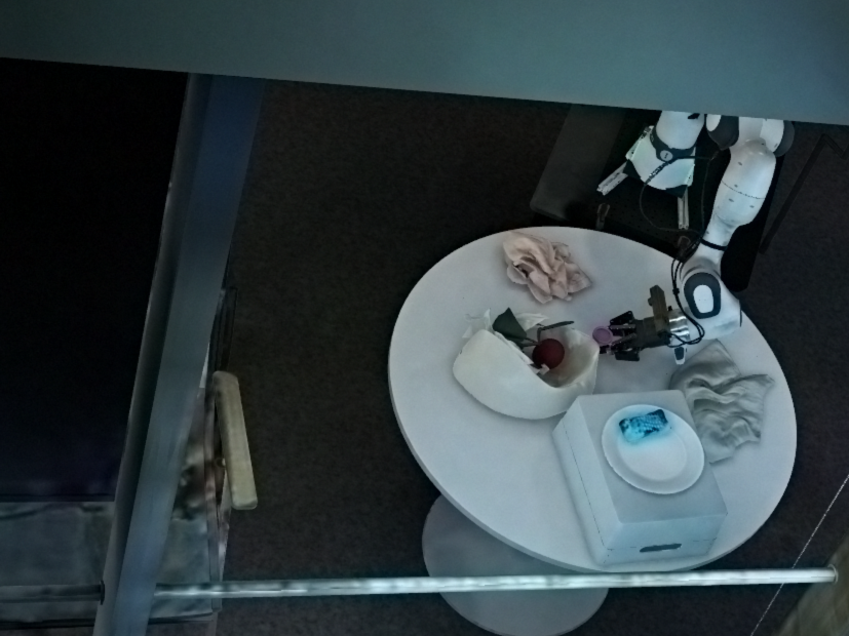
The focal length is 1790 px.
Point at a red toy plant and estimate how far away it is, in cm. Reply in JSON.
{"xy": [549, 359], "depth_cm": 418.1}
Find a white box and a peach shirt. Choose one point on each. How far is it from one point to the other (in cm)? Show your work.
White box: at (614, 539), depth ≈ 386.1 cm
Peach shirt: at (538, 263), depth ≈ 437.6 cm
Difference in the image plane ≈ 63.7 cm
Depth difference = 437.6 - 386.1 = 51.5 cm
Total distance = √(difference in the image plane² + depth difference²) = √(63.7² + 51.5²) = 81.9 cm
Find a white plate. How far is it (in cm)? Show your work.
Location: (671, 451)
Edges: (604, 424), (701, 473)
Size in pixels = √((701 - 604)² + (473 - 424)²) = 109 px
Physical size ≈ 23.8 cm
Depth = focal length × physical size / size in pixels = 1790 × 23.8 / 109 = 390.8 cm
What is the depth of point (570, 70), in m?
2.393
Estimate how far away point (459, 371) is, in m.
4.100
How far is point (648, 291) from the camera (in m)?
4.498
